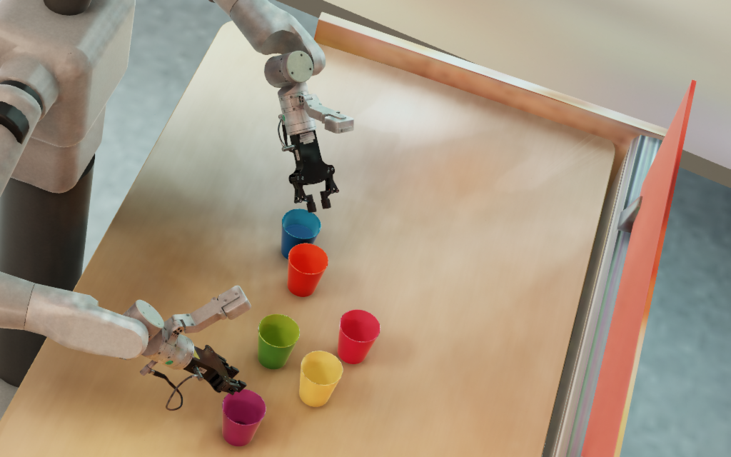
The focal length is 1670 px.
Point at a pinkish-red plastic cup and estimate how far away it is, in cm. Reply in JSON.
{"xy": [350, 349], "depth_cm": 299.5}
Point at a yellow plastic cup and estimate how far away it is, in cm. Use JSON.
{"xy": [315, 374], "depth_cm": 297.6}
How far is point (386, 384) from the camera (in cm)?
302.2
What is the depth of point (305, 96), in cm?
306.6
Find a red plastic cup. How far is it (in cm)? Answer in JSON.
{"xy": [307, 264], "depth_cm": 313.1}
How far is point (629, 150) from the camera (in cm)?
352.7
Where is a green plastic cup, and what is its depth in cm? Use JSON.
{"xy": [283, 330], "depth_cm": 299.7}
